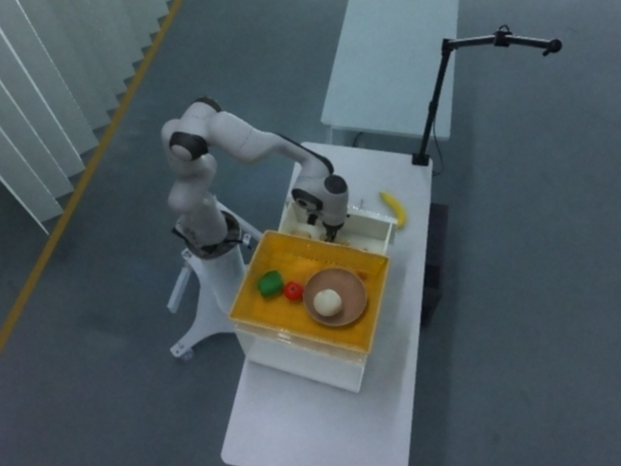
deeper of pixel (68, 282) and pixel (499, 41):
pixel (68, 282)
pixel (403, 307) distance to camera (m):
1.97
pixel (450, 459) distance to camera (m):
2.38
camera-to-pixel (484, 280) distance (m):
2.84
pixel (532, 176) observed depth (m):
3.19
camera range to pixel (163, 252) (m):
2.99
